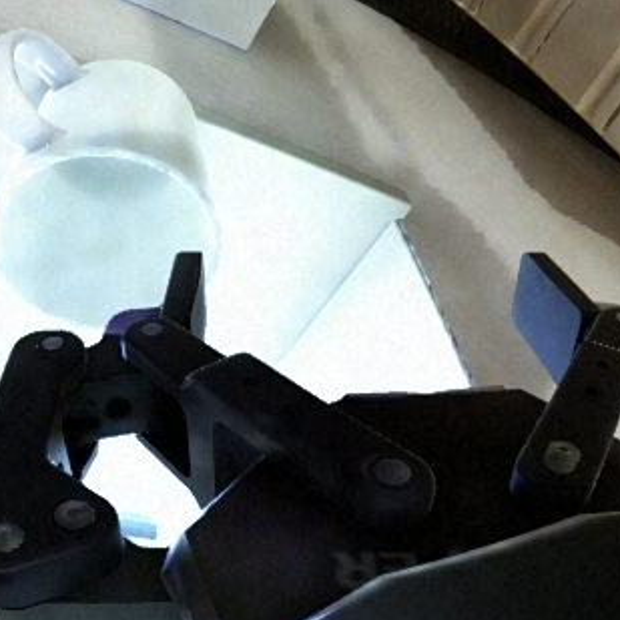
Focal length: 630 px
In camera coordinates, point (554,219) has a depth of 23 inches.
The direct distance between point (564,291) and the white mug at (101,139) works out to 6 inches.
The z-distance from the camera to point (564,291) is 6 inches.
